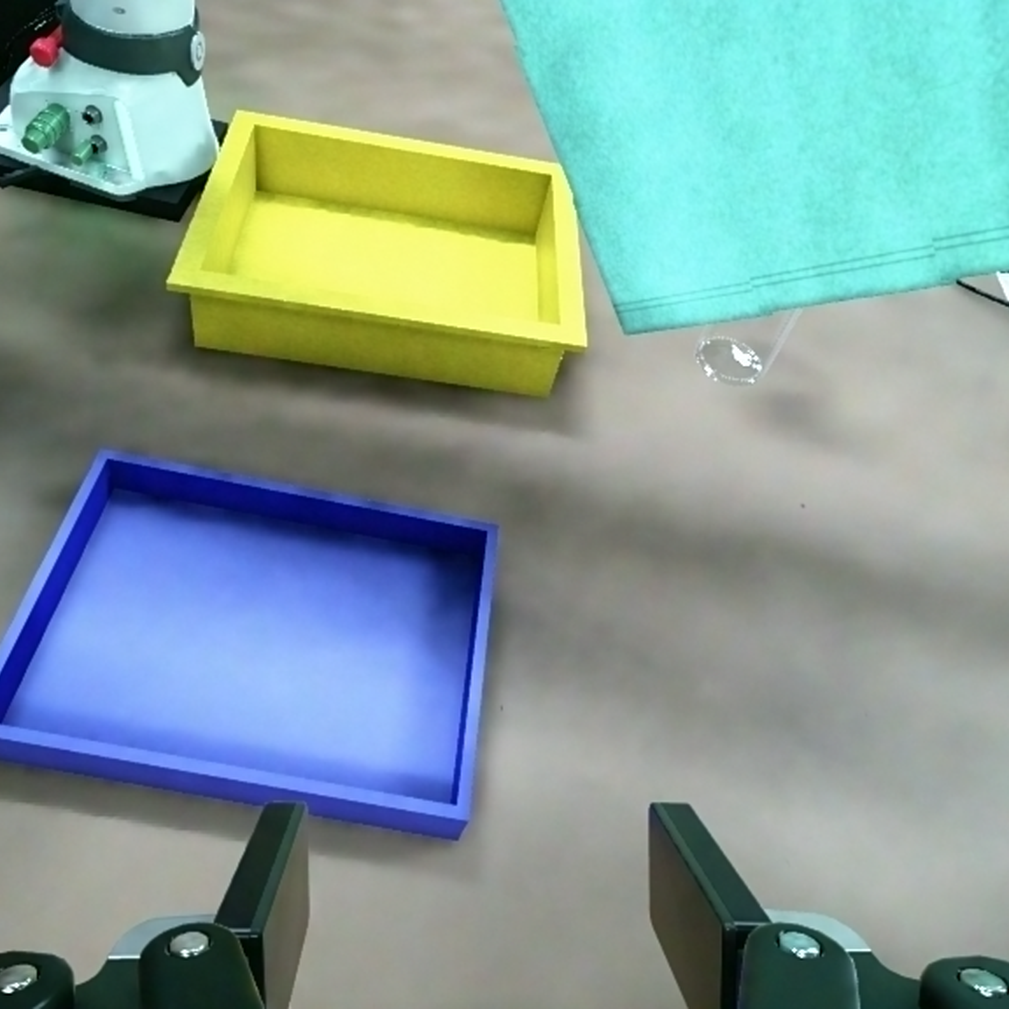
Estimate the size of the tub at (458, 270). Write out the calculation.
Physical size ≈ 35.3 cm
Opposite edges: (190, 224), (581, 284)
Size in pixels = √((581 − 190)² + (284 − 224)²) = 396 px
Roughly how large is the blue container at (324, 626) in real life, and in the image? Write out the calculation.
Physical size ≈ 30.5 cm
Opposite edges: (23, 599), (483, 681)
Size in pixels = √((483 − 23)² + (681 − 599)²) = 467 px
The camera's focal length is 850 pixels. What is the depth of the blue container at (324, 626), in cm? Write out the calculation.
Distance from the camera = focal length × physical size / size in pixels = 850 × 30.5 / 467 = 55.5 cm
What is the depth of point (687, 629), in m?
0.658
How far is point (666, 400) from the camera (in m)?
0.817
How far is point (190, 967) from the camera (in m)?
0.095
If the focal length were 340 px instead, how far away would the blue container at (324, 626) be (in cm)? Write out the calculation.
Distance from the camera = focal length × physical size / size in pixels = 340 × 30.5 / 467 = 22.2 cm
